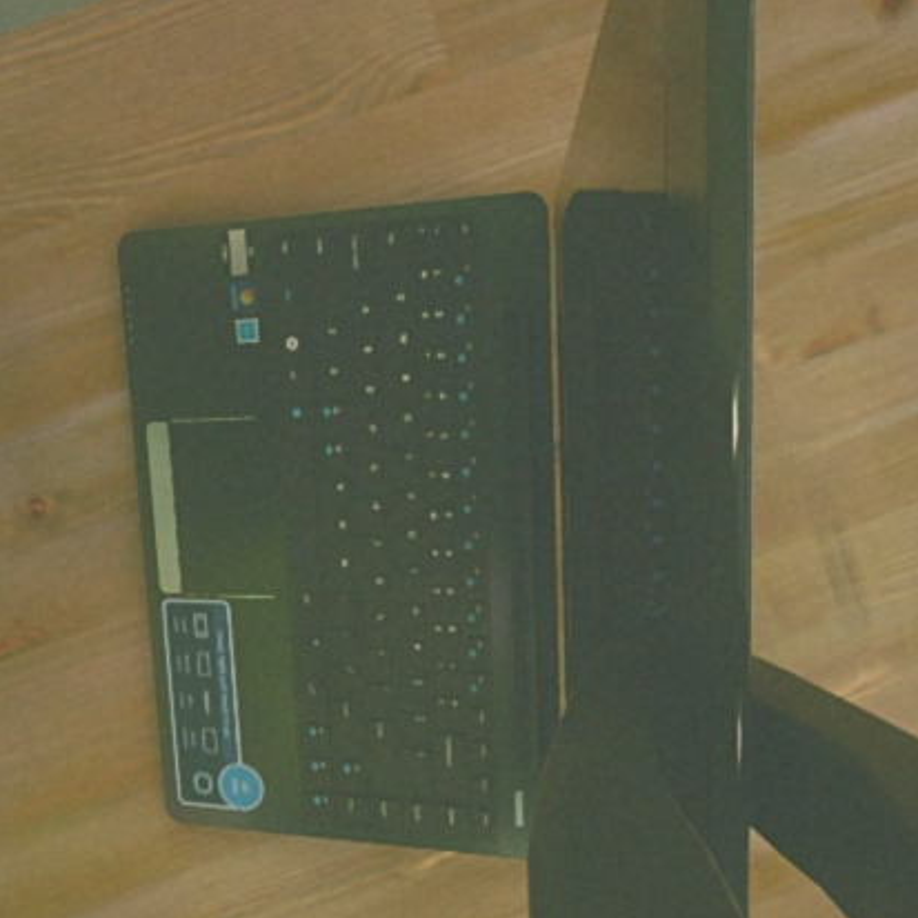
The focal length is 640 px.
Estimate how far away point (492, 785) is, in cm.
29.1
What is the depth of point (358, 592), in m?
0.294
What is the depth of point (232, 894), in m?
0.344
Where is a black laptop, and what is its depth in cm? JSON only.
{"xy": [427, 559], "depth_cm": 28.6}
